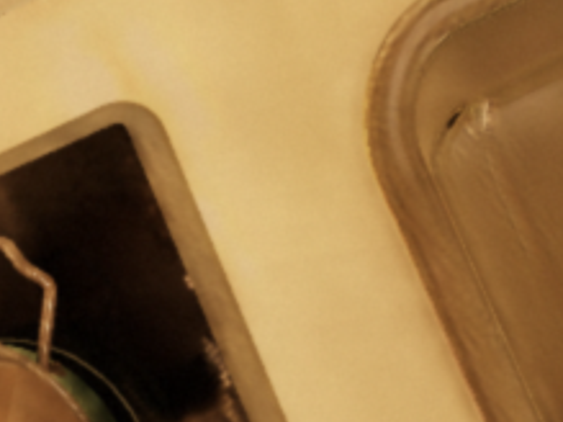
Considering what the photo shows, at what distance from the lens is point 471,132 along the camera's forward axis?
276 millimetres

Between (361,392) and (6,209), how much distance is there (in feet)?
0.371

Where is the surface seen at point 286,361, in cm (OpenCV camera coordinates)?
(0.2, 4.2, 22.2)

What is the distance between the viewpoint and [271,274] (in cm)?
22.5

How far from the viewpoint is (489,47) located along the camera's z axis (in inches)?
9.27

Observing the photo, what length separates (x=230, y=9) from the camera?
233 mm

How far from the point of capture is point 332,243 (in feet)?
0.728

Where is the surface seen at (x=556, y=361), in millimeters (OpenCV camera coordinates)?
(93, 51, 264)

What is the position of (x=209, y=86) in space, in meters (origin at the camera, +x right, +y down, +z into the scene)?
(-0.020, -0.035, 0.233)

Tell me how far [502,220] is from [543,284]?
0.026m

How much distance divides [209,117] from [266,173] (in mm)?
23

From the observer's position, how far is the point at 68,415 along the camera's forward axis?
228mm

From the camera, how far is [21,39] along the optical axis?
0.246m

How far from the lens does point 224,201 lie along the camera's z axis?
0.752 feet

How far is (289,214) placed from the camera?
0.225m
